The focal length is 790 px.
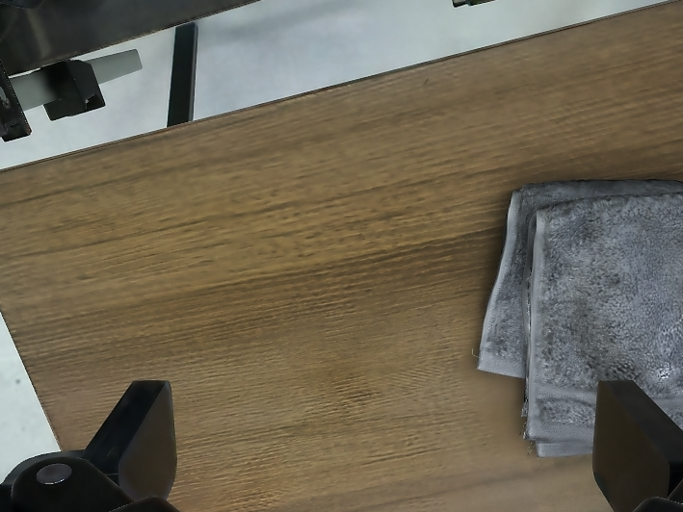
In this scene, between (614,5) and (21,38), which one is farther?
(614,5)

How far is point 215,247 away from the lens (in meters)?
0.513

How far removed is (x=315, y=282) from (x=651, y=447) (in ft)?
1.284

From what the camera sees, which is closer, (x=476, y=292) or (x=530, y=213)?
(x=530, y=213)

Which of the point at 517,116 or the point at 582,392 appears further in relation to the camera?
the point at 582,392

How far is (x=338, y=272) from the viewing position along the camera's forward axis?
51.1 centimetres

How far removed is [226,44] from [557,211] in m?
0.824

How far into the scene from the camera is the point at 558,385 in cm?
50.6

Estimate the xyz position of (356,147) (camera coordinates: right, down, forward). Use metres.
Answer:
(0.009, -0.066, 0.483)

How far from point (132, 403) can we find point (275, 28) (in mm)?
1071

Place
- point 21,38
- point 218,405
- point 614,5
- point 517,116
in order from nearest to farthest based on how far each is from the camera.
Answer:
point 21,38 → point 517,116 → point 218,405 → point 614,5

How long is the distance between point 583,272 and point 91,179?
310 mm

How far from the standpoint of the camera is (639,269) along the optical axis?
1.533 ft

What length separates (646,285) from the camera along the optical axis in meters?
0.472

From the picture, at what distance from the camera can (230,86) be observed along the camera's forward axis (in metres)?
1.186

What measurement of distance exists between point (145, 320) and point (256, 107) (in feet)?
0.545

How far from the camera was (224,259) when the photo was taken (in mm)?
515

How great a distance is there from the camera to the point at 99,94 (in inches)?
20.63

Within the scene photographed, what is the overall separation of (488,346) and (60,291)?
288mm

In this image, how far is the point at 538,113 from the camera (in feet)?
1.530

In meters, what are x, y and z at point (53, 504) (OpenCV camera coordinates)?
(-0.039, 0.034, 0.106)

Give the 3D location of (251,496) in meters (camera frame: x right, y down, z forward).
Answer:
(-0.065, 0.175, 0.577)

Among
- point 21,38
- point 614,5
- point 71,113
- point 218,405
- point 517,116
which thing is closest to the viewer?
point 21,38
